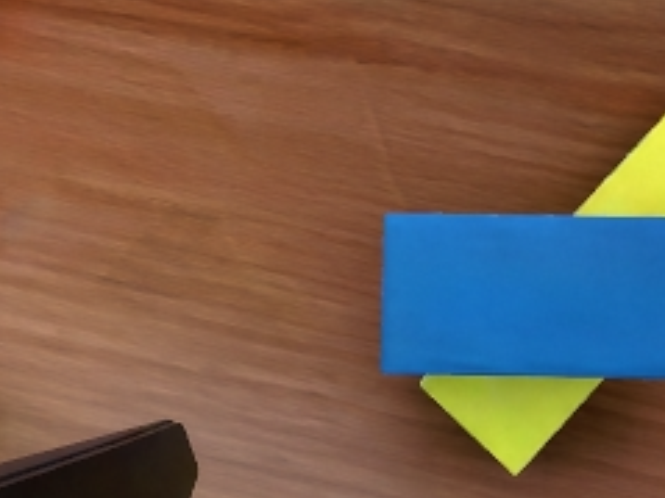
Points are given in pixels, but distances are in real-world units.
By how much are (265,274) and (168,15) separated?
0.072 m

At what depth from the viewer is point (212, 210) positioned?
172 millimetres

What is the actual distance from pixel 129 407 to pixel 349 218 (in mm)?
71

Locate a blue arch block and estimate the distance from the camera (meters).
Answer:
[594,301], 0.110 meters

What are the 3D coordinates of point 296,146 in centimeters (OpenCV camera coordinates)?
(-0.7, -2.6, 17.0)

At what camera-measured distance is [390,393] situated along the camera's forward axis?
158 millimetres

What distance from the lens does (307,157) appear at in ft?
0.555

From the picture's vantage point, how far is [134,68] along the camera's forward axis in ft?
0.592

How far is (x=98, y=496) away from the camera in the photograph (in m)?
0.074

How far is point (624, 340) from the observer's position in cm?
10.8

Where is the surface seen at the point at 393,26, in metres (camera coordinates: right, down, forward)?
(0.017, -0.056, 0.169)

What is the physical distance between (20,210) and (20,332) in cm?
3.1

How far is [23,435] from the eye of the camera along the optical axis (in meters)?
0.173

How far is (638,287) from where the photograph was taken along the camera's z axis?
10.8 cm
